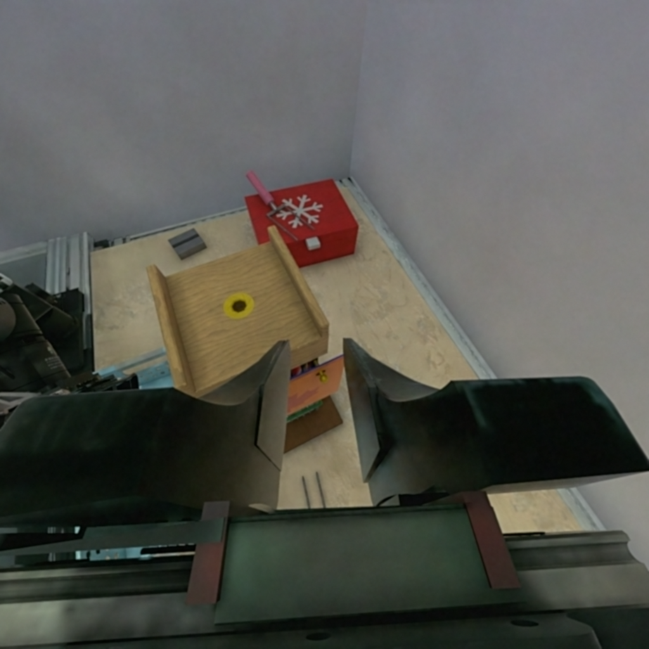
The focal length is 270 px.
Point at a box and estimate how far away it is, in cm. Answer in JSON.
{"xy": [327, 217], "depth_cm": 61.6}
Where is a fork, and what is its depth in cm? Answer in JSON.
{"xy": [253, 177], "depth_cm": 59.6}
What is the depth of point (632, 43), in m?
0.253
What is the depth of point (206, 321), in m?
0.210
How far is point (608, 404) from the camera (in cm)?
3.4
